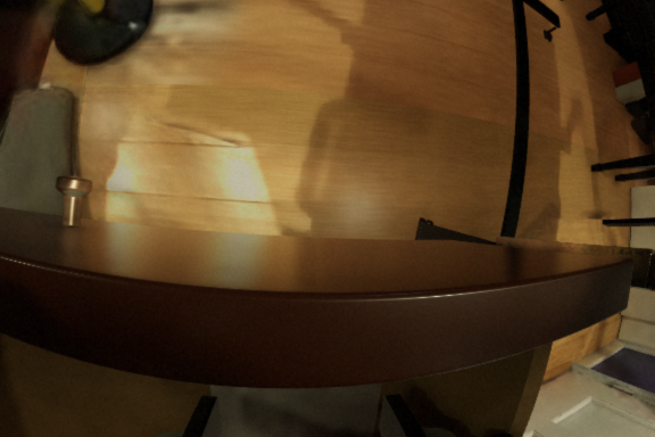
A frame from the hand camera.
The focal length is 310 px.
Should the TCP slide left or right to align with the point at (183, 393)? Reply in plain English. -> Measured against the claw, the point at (183, 393) lies left.
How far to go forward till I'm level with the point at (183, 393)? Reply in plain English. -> Projected onto the approach axis, the distance from the fingertips to the point at (183, 393) comes to 8 mm.
